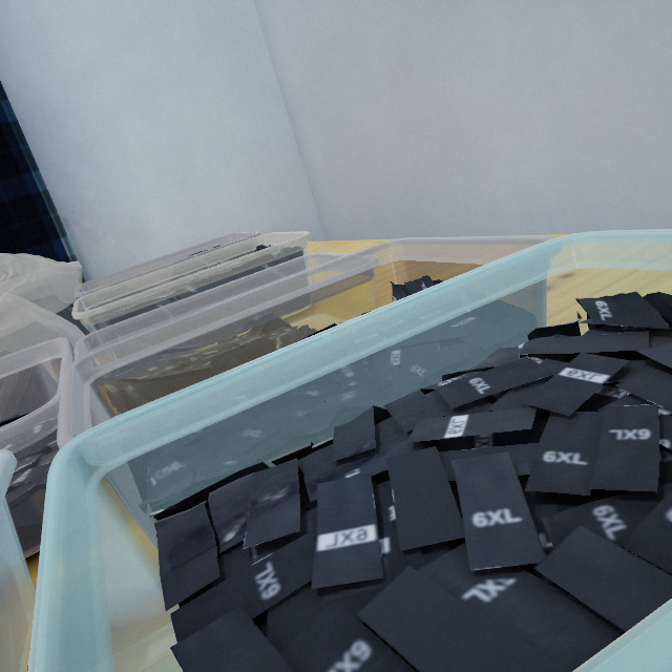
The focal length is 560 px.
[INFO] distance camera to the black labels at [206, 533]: 12 centimetres.
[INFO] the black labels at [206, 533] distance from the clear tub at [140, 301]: 26 centimetres.
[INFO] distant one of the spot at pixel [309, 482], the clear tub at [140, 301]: The clear tub at [140, 301].
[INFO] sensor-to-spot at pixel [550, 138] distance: 42 centimetres.
